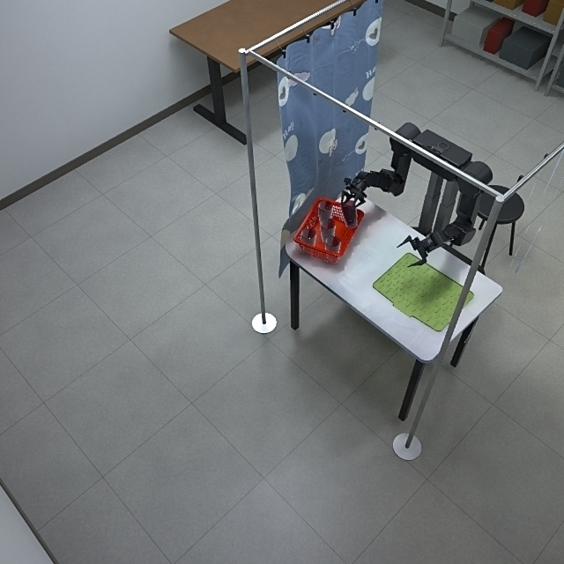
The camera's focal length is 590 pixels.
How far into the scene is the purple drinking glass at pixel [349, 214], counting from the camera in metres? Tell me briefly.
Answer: Roughly 2.91 m.
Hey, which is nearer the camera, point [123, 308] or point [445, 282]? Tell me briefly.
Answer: Point [445, 282] is in front.
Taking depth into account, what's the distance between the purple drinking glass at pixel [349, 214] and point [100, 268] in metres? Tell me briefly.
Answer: Around 1.90 m, point to point.
